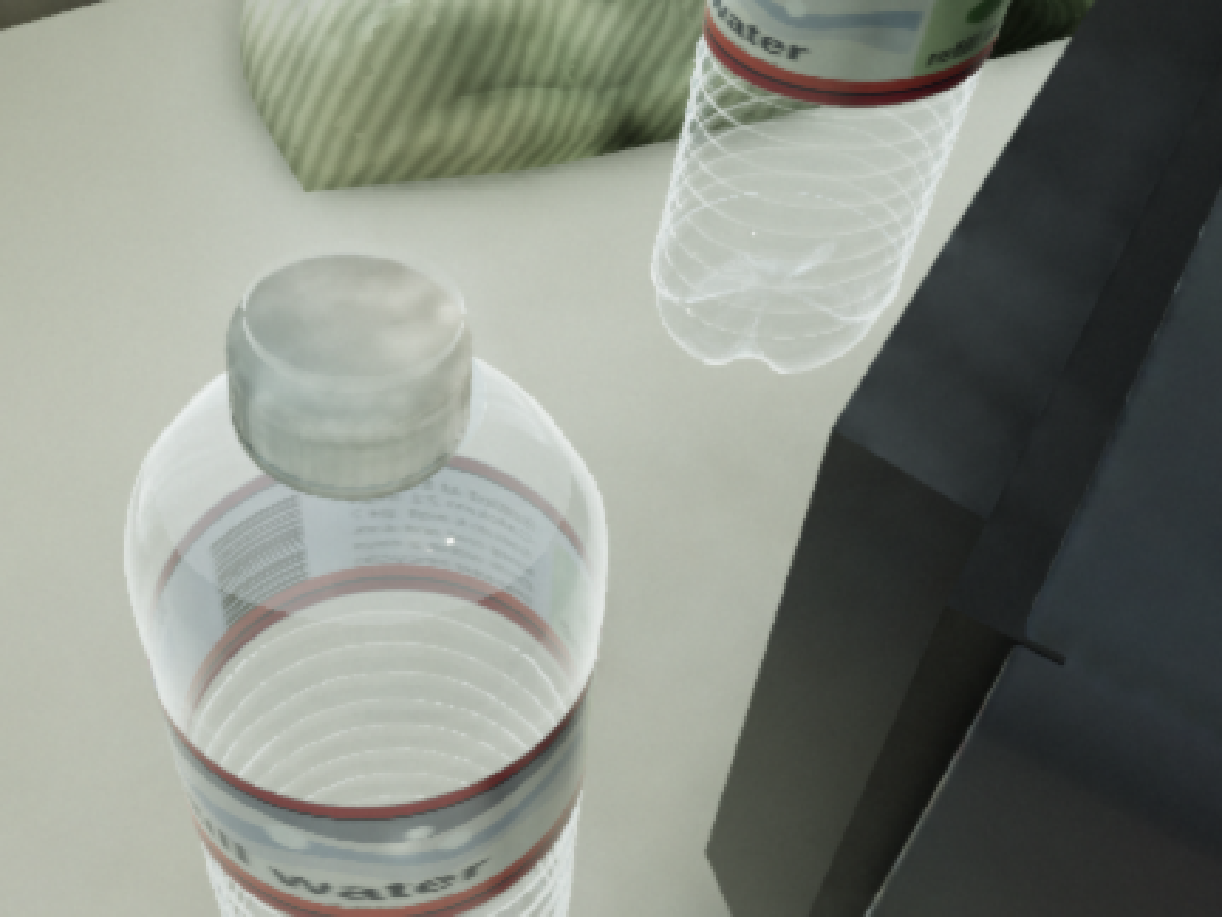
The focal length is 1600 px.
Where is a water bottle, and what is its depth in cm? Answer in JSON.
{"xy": [855, 75], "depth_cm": 34.6}
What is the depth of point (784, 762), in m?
0.246
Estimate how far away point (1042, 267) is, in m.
0.209
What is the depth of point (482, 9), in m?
0.468
